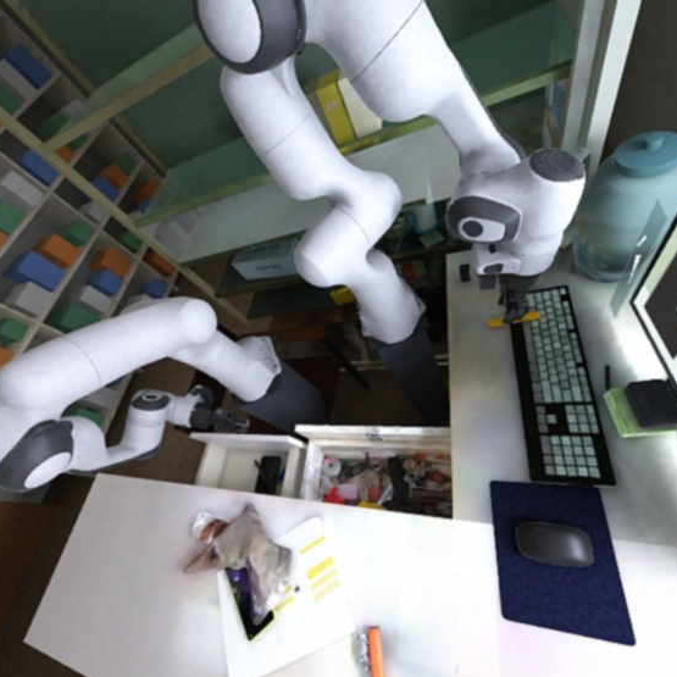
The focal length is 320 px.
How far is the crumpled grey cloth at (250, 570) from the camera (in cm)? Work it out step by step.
True span ≈ 20.9 cm
Edges: (216, 536), (280, 600)
Span in pixels = √((280 − 216)² + (600 − 536)²) = 91 px
Distance = focal length × true span ÷ span in pixels = 320 × 20.9 ÷ 91 = 73.5 cm
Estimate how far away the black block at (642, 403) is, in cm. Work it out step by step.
True span ≈ 10.0 cm
Edges: (636, 381), (652, 435)
Span in pixels = √((652 − 636)² + (435 − 381)²) = 56 px
Distance = focal length × true span ÷ span in pixels = 320 × 10.0 ÷ 56 = 57.1 cm
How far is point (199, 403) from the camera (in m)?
1.014
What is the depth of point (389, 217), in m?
0.612
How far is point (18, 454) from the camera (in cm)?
48.5
